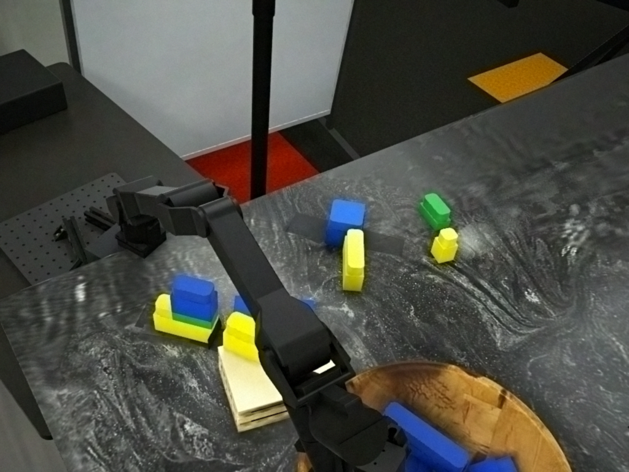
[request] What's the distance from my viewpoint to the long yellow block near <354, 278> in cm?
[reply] 110.0 centimetres
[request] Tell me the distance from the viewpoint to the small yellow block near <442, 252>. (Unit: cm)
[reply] 116.6 centimetres
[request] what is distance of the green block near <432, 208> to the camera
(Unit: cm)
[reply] 124.0 centimetres
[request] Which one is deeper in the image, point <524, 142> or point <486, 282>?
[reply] point <524, 142>
